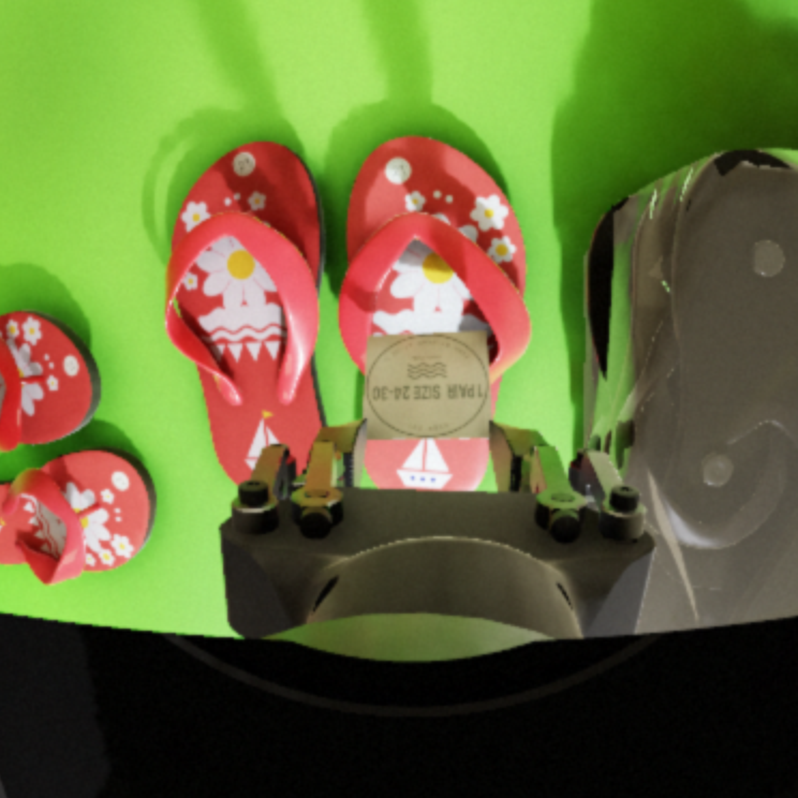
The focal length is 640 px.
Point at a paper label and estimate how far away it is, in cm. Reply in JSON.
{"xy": [400, 393], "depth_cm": 24.6}
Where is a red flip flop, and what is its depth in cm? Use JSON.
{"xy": [48, 518], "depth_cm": 36.2}
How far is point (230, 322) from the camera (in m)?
0.297
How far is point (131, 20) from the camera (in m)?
0.273
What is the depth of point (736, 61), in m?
0.223
